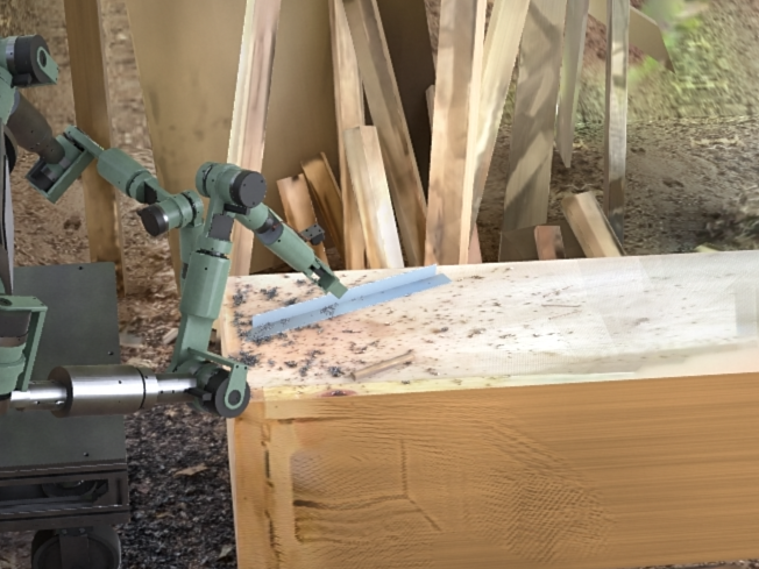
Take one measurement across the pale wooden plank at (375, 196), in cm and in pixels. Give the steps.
True size ≈ 7.1 cm
Endpoints: (356, 201), (389, 194)
Size in pixels = √((389 − 356)² + (201 − 194)²) = 34 px
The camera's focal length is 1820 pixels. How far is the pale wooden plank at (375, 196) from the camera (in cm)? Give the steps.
Depth = focal length × true size ÷ size in pixels = 1820 × 7.1 ÷ 34 = 380.1 cm
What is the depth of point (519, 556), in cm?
310.5
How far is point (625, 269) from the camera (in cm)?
317.0
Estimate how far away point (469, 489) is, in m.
3.002
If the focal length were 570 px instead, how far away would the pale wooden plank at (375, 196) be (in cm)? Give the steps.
Depth = focal length × true size ÷ size in pixels = 570 × 7.1 ÷ 34 = 119.0 cm
